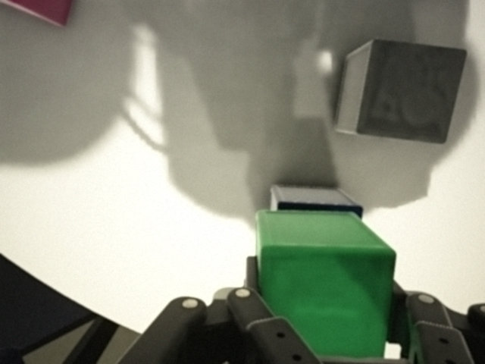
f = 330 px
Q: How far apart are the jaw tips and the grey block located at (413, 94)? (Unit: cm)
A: around 11.5 cm
